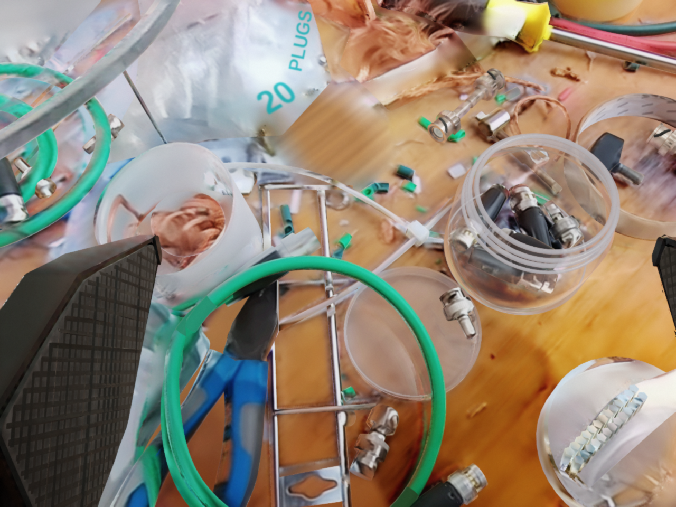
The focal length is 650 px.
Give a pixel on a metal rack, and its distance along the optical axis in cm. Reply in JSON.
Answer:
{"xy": [314, 486], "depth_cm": 28.1}

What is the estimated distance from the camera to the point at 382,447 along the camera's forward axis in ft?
0.92

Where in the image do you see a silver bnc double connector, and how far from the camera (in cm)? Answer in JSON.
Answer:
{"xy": [449, 119], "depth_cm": 35.4}

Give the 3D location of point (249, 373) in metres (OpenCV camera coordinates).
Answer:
(-0.039, 0.052, 0.282)

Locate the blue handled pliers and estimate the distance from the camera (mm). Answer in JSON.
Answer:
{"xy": [236, 372], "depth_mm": 282}

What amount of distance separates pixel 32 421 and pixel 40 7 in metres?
0.40

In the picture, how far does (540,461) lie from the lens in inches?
11.17

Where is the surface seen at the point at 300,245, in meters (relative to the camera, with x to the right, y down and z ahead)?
(-0.017, -0.003, 0.296)

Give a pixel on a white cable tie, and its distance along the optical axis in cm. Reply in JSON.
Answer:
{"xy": [243, 178], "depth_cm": 34.6}

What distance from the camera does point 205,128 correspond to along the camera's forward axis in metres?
0.36

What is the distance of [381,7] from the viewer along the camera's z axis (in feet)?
1.31

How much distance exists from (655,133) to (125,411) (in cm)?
33.8

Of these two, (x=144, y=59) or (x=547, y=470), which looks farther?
(x=144, y=59)

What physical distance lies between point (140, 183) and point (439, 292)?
157mm

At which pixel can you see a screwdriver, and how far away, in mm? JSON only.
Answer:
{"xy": [524, 25], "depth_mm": 379}

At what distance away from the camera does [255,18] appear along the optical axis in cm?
38.1

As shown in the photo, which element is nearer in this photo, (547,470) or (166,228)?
(547,470)

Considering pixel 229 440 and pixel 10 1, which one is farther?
pixel 10 1

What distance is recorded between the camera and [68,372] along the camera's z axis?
0.08 metres

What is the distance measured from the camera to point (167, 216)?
0.32 meters

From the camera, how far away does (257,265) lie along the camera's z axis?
0.28 meters
